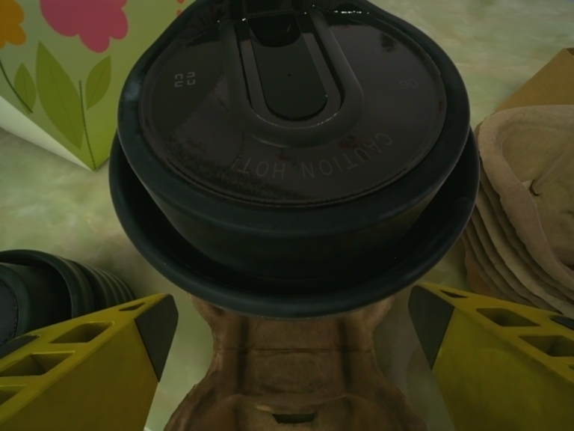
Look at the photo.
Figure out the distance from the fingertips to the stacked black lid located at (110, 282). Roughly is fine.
11 centimeters
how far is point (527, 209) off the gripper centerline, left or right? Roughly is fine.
Right 10 centimeters
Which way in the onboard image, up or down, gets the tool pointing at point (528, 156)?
Up
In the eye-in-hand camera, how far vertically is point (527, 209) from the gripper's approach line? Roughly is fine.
Up 3 centimeters
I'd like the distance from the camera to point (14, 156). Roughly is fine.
21 centimeters
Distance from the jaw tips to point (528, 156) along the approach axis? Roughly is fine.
6 centimeters
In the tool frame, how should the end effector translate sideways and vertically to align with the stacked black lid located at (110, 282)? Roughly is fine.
Left 10 centimeters / down 3 centimeters
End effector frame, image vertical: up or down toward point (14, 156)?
Up
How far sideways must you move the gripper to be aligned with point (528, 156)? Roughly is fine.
Right 13 centimeters
